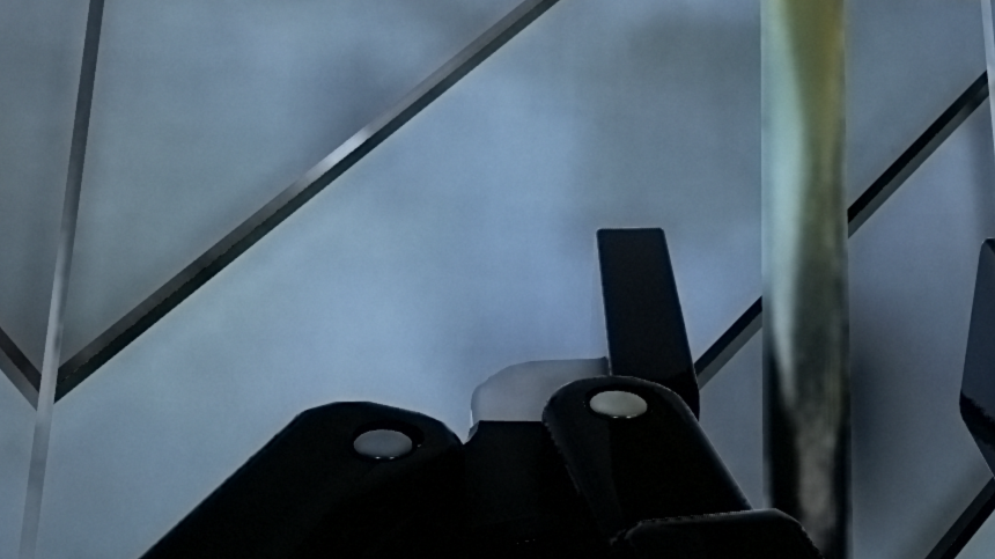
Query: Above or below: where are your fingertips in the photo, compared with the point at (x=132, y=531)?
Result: above
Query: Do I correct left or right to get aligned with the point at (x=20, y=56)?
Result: left
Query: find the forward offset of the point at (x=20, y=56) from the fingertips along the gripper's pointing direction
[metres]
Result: 0.065 metres
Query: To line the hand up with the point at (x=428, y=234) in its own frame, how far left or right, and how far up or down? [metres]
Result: left by 0.044 metres; down by 0.017 metres
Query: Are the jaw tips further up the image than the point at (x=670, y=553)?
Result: yes
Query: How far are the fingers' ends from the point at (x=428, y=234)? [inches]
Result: 3.1 inches
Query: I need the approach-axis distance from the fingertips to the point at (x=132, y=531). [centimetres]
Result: 3.0 centimetres
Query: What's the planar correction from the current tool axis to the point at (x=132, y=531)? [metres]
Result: left by 0.082 metres; down by 0.044 metres
